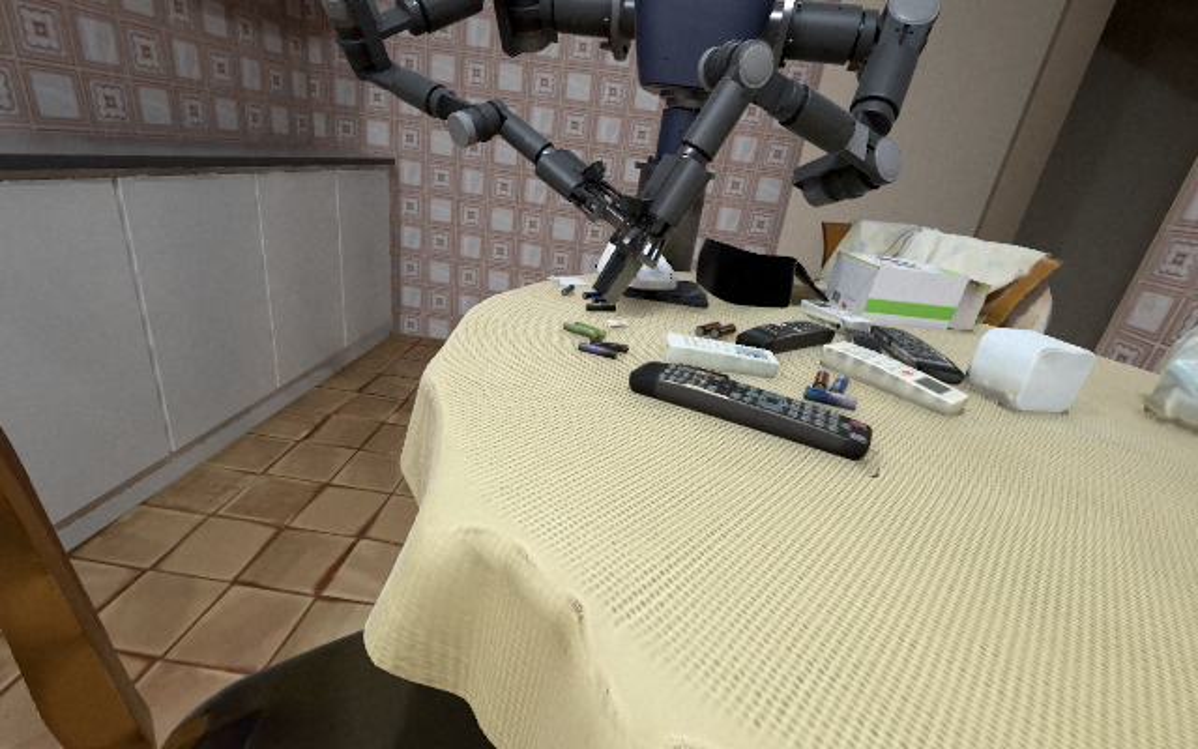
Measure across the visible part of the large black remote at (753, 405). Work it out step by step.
Actual size ≈ 20.6 cm
Endpoints: (634, 369), (870, 442)
Apparent size = √((870 - 634)² + (442 - 369)²) = 247 px
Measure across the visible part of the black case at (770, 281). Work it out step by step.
Actual size ≈ 22.9 cm
Endpoints: (696, 265), (825, 294)
Apparent size = √((825 - 696)² + (294 - 265)²) = 132 px
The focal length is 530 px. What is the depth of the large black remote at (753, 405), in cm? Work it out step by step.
Depth = focal length · actual size / apparent size = 530 · 20.6 / 247 = 44.2 cm
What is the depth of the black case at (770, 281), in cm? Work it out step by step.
Depth = focal length · actual size / apparent size = 530 · 22.9 / 132 = 91.9 cm
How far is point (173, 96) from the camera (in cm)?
173.7
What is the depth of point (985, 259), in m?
1.08
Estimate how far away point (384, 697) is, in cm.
55.8
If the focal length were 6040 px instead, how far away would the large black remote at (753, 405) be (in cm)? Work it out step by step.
Depth = focal length · actual size / apparent size = 6040 · 20.6 / 247 = 503.7 cm
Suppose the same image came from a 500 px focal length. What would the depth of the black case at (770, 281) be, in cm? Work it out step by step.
Depth = focal length · actual size / apparent size = 500 · 22.9 / 132 = 86.7 cm
